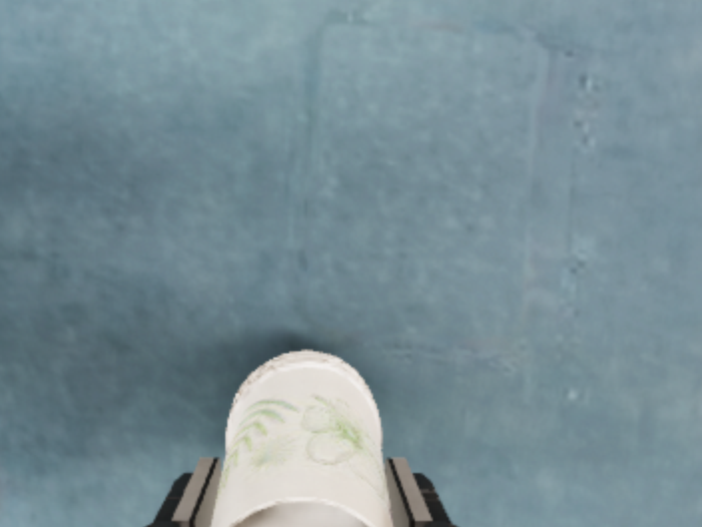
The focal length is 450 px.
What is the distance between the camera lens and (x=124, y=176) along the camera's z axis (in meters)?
0.224

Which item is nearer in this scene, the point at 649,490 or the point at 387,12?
the point at 387,12

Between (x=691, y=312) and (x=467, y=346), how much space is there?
119 mm

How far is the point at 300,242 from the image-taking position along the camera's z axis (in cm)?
23.6

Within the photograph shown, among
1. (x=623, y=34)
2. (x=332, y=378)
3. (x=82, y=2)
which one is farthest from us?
(x=623, y=34)

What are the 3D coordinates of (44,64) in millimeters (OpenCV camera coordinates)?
(-157, -102, 215)

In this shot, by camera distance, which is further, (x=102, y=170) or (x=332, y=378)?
(x=102, y=170)

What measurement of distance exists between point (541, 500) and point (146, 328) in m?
0.237

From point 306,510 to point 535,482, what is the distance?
19.1 centimetres

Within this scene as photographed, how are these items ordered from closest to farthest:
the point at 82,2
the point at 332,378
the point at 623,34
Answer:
the point at 332,378 → the point at 82,2 → the point at 623,34

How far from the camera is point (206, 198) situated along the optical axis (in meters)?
0.230

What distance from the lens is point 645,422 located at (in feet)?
0.865

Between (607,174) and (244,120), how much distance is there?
0.623 feet

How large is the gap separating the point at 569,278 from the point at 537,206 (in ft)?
0.138

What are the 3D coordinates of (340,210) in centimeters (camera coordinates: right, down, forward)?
(-0.7, -2.8, 23.7)

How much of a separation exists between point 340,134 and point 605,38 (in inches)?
5.58

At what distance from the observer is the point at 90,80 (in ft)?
0.716

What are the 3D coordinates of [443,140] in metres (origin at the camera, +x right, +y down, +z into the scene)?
(0.047, -0.063, 0.238)

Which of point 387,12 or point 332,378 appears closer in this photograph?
point 332,378

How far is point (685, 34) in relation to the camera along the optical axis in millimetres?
244

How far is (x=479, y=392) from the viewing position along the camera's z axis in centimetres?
25.4

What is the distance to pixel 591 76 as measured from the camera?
242mm

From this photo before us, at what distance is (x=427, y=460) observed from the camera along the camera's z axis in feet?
0.836
